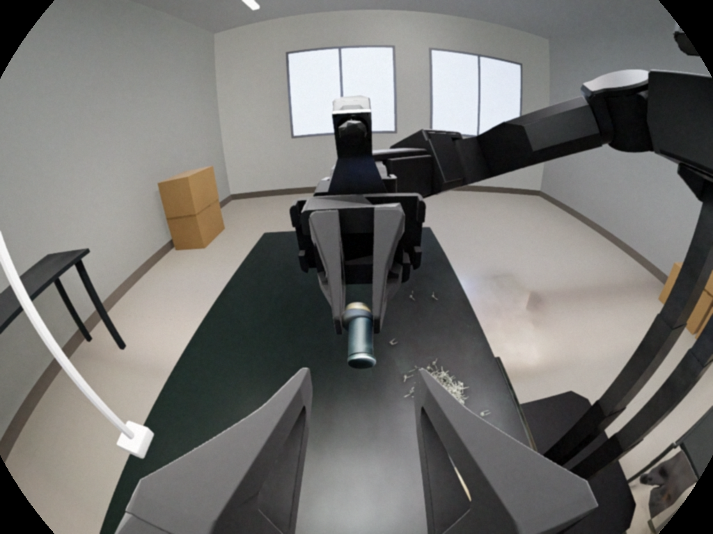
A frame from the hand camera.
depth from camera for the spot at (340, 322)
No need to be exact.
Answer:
Approximately 0.14m
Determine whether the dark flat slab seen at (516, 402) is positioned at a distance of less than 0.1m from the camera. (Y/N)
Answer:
N
